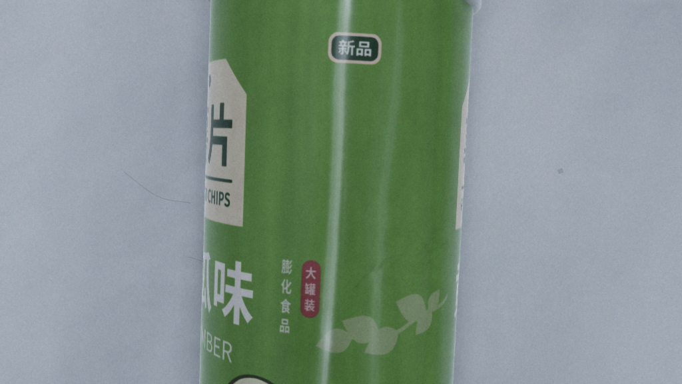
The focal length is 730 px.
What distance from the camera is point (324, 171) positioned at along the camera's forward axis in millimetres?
153

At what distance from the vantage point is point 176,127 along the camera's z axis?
8.63 inches

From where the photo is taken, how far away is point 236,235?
16.2cm

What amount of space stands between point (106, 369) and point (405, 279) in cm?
11.4

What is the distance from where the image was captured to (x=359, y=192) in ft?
0.503

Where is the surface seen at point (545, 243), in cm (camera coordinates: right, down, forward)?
(6.2, 1.6, 22.2)

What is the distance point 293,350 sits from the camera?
0.156m

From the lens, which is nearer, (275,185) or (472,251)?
(275,185)

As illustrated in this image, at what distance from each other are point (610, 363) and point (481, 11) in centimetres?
11.4

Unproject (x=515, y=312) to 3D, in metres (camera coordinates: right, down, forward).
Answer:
(0.054, 0.037, 0.223)

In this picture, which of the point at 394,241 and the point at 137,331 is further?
the point at 137,331

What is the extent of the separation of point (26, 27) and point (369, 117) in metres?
0.123

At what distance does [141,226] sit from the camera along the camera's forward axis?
221 mm

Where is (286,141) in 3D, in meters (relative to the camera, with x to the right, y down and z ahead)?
(-0.011, -0.011, 0.154)

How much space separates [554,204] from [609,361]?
52mm

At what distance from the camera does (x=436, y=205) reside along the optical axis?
16.3cm

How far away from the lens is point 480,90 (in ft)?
0.717

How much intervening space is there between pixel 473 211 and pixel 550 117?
36 mm

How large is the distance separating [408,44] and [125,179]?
10.7 centimetres

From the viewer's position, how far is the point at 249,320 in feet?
0.526

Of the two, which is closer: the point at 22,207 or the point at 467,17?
the point at 467,17
